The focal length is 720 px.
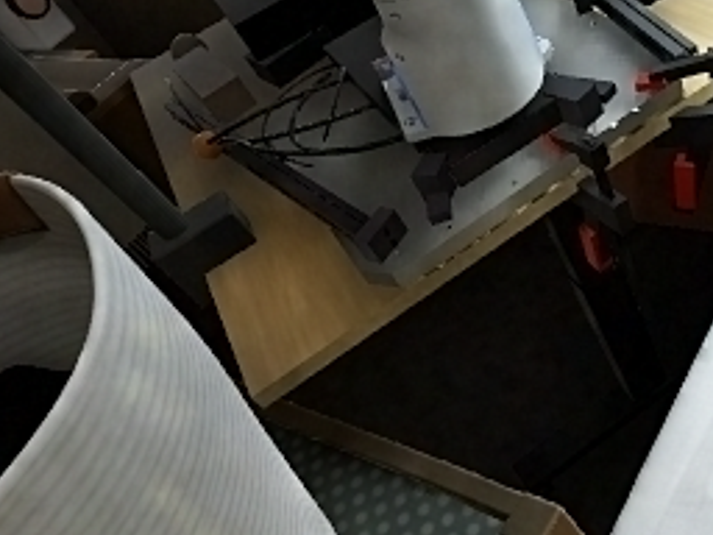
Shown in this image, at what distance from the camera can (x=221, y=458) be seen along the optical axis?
1.506ft

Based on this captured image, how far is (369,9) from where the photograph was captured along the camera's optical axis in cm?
118.5

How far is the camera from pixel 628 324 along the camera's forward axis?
3.651 feet

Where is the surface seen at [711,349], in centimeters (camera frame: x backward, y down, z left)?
(-57.3, 7.3, -31.1)

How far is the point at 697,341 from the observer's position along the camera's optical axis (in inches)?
49.11

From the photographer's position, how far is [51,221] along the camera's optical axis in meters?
0.561

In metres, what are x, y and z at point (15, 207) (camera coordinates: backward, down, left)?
(-0.566, -0.038, 0.213)

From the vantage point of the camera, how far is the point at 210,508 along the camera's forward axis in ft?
1.441

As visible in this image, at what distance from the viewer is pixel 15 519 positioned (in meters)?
0.340

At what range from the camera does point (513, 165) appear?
73.7 cm

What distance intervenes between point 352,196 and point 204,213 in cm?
17.8

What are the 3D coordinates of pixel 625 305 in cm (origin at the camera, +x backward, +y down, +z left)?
(-108.6, 6.1, -43.2)

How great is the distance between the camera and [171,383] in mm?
429
